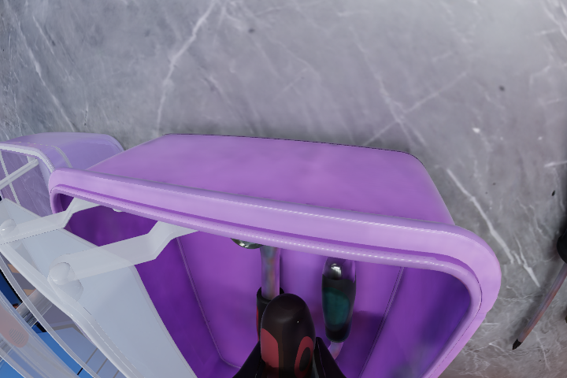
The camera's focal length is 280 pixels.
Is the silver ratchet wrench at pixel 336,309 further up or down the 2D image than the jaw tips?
The silver ratchet wrench at pixel 336,309 is further up in the 2D image.
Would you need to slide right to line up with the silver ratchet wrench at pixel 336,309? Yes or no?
yes
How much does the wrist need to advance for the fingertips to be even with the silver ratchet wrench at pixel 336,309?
Something like 1.4 centimetres.
